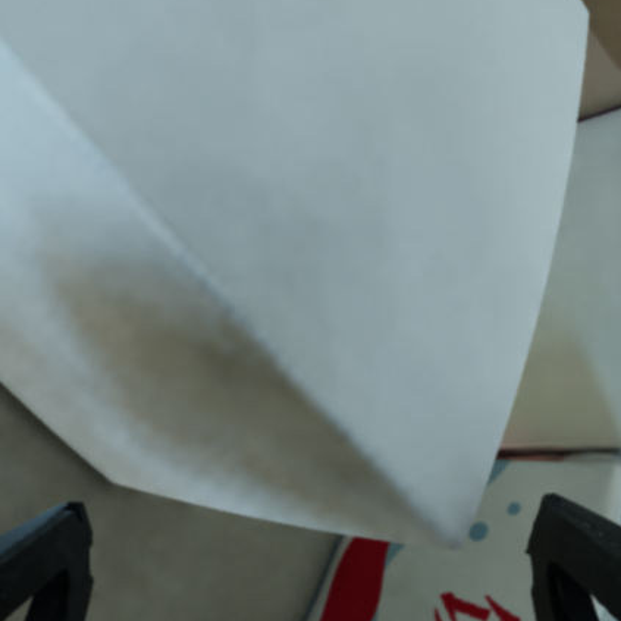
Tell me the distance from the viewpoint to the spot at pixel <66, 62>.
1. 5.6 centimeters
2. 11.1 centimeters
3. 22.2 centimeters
1
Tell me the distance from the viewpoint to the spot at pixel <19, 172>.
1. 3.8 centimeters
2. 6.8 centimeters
2
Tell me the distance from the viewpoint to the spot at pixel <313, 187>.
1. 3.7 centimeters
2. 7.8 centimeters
2
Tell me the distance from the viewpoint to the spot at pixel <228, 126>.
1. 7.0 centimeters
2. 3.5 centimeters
1
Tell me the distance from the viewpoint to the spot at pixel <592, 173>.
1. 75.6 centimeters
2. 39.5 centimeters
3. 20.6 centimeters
2
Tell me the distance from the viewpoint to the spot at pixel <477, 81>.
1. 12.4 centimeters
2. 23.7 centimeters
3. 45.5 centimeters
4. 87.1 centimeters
1
